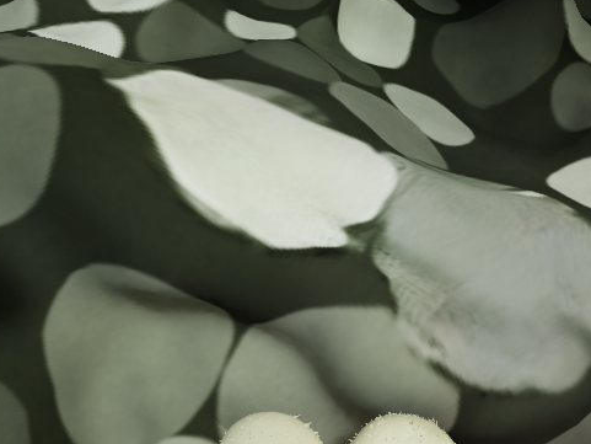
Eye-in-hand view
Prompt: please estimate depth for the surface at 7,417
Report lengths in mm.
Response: 210

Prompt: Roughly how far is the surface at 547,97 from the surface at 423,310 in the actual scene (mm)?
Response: 259

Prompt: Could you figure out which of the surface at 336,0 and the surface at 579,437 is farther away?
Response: surface at 336,0

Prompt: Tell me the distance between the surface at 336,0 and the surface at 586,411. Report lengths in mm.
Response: 287

